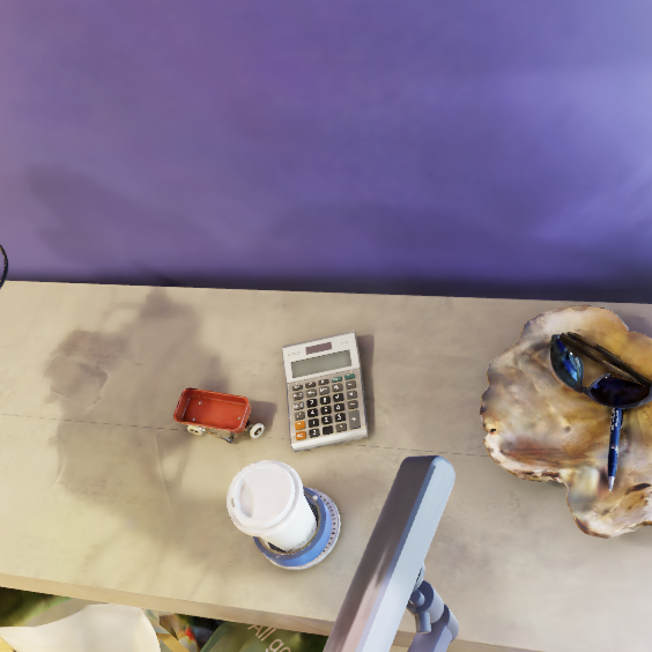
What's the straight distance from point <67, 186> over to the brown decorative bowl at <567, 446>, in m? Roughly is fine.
0.7
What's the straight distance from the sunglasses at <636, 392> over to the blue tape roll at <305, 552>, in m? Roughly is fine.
0.4
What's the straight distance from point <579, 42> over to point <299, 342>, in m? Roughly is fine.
0.6
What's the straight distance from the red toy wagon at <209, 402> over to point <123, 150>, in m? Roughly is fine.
0.3
